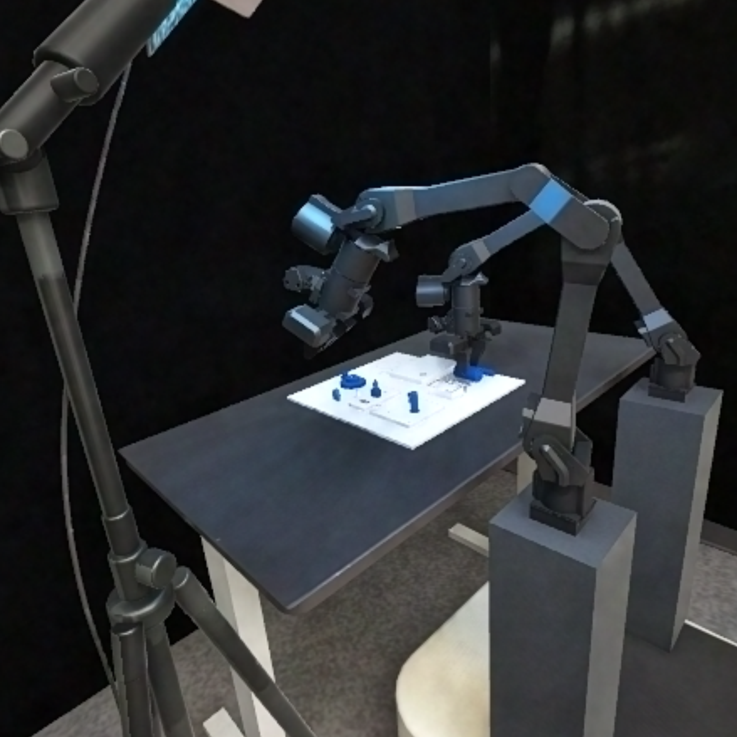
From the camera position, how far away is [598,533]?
2.233 ft

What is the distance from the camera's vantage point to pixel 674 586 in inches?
43.39

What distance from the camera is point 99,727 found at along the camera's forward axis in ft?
4.347

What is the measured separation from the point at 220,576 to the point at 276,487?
19.5cm

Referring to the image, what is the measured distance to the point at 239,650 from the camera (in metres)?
0.530

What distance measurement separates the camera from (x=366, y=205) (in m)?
0.629

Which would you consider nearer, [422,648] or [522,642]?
[522,642]

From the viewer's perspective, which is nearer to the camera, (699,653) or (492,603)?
(492,603)

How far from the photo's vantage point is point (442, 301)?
1097 mm

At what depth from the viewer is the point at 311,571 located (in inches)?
24.94

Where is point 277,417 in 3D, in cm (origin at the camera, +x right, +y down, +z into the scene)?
(-20.6, 10.7, 107.8)

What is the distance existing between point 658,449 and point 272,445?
0.752 metres

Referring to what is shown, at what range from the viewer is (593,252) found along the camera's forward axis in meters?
0.555

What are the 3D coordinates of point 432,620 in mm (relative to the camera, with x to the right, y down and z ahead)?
(188, 801, 1628)

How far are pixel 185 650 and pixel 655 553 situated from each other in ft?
4.449

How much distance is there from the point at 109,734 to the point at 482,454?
130.3cm

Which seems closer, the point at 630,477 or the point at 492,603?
the point at 492,603
